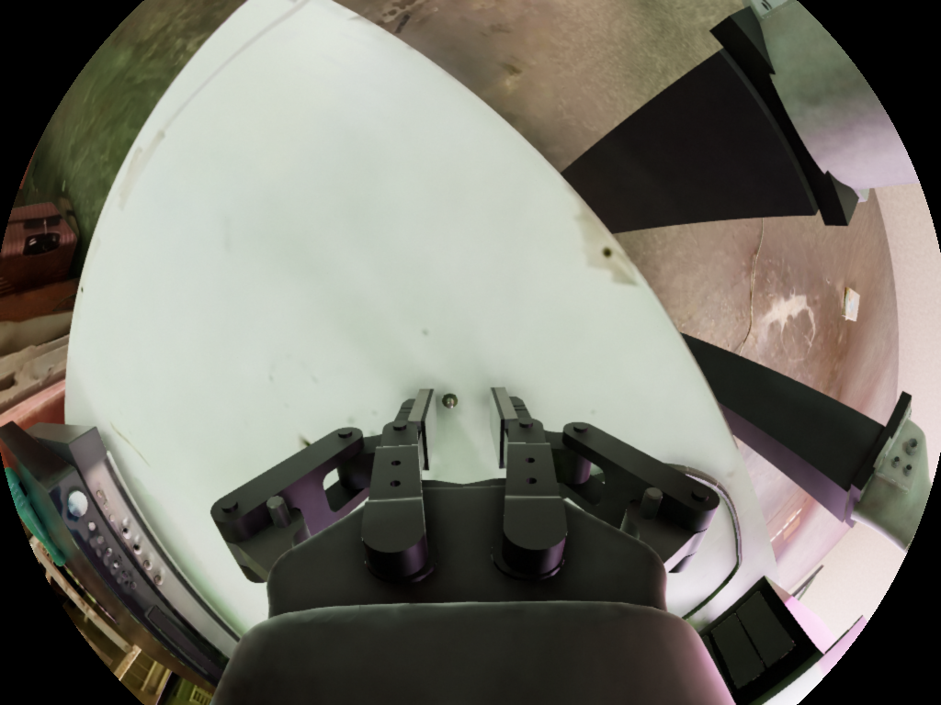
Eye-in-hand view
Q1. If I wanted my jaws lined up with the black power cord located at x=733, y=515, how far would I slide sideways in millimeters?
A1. right 223mm

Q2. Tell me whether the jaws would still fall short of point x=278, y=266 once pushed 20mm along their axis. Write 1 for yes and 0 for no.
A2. 0

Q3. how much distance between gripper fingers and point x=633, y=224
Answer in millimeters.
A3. roughly 434mm

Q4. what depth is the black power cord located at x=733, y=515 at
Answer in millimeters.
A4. roughly 191mm

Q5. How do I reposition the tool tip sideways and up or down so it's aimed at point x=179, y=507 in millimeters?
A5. left 244mm / down 109mm

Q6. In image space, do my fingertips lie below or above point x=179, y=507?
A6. above

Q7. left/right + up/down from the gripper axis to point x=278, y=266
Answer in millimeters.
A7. left 90mm / up 70mm

